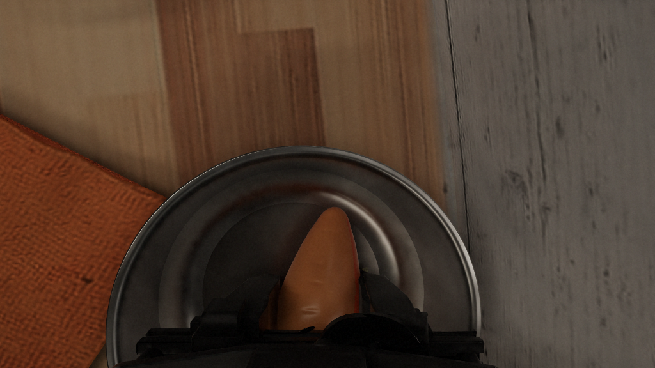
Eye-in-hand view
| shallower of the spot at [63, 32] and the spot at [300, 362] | the spot at [300, 362] |
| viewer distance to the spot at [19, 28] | 17.1 cm |
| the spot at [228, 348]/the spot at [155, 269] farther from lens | the spot at [155, 269] |
